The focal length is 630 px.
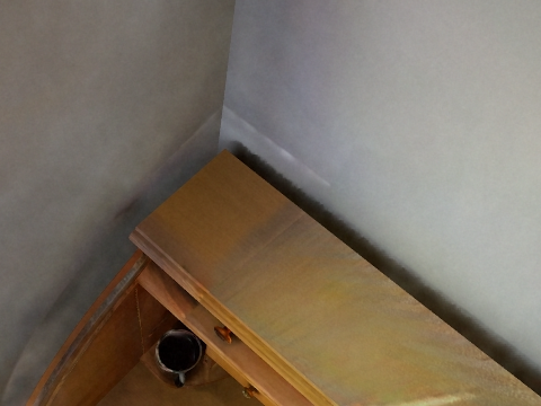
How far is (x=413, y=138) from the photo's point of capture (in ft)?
2.378

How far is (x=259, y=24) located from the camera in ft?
2.524

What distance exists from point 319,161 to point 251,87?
138 millimetres

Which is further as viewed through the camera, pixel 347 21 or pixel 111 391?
pixel 111 391

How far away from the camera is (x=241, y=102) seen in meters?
0.901

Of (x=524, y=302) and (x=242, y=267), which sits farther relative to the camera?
(x=242, y=267)

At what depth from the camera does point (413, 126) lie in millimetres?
713

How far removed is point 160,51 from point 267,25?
14.0cm

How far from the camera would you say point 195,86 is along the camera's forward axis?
0.827m

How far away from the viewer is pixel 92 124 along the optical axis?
685mm

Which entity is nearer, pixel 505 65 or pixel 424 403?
pixel 505 65

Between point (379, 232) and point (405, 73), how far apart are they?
0.916 ft

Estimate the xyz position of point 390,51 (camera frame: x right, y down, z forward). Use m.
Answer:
(0.125, -0.159, 0.664)

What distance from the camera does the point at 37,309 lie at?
86.3 cm

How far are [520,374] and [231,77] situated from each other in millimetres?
573

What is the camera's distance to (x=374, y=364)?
80.8 centimetres

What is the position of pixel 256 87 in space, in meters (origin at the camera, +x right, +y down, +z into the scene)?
(-0.019, -0.157, 0.856)
